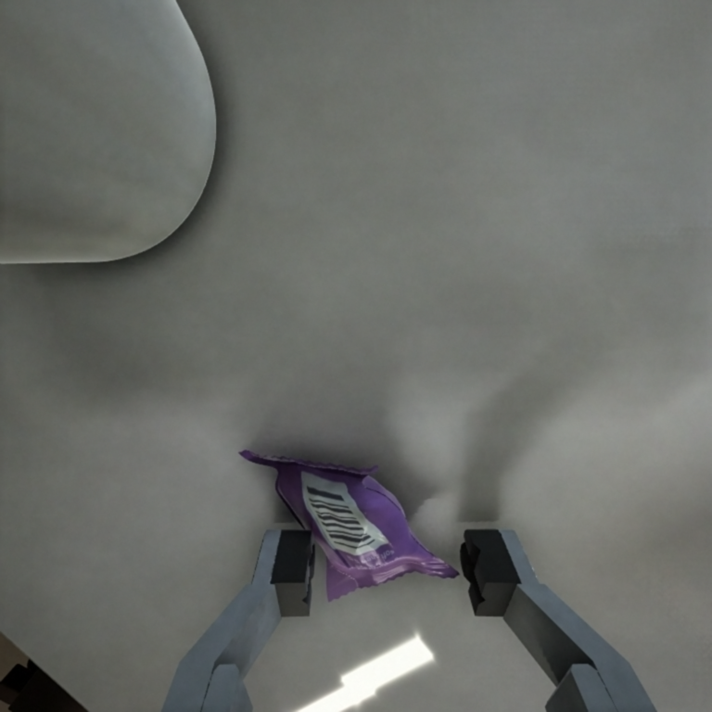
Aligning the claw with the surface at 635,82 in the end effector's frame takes 6 cm to the right and 13 cm up.
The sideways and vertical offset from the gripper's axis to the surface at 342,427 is 2 cm to the left and 3 cm up.
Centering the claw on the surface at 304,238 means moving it 3 cm to the left and 9 cm up.
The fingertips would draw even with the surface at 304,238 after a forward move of 3 cm.
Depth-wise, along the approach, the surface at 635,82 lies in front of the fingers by 4 cm.
